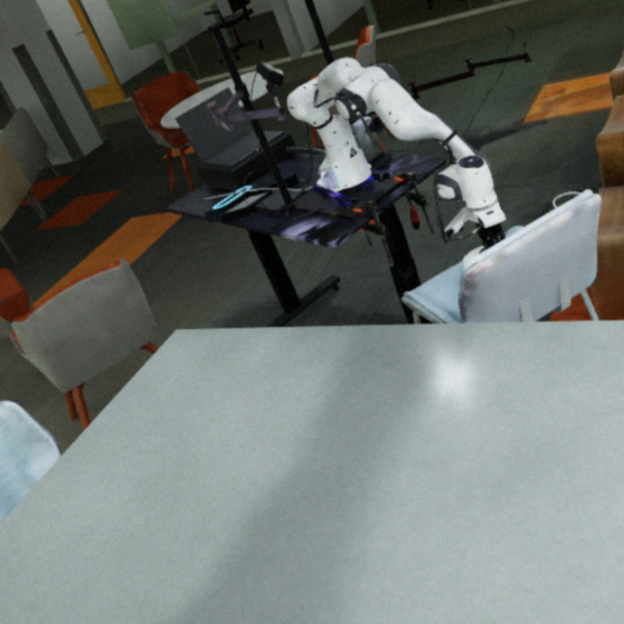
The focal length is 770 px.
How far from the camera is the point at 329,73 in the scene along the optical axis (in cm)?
236.3

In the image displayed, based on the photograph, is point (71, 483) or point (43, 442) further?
point (43, 442)

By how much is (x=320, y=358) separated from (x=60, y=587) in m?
0.699

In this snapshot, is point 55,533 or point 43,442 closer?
point 55,533

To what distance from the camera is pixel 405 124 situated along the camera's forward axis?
2.191 meters

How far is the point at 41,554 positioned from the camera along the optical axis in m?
1.508

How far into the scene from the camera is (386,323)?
140.27 inches

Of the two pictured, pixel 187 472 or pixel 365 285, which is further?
pixel 365 285

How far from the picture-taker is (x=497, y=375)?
4.804 feet

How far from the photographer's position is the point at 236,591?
1.260m

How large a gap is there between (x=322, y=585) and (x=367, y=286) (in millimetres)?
2770

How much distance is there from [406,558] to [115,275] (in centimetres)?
217.6

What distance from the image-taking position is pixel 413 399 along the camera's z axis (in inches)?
58.85

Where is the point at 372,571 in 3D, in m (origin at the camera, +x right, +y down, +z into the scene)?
(0.093, 0.402, 1.195)

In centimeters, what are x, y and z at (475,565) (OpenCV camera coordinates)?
(24.1, 37.3, 113.5)

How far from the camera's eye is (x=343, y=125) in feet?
8.623

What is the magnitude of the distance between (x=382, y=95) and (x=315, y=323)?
5.713 ft

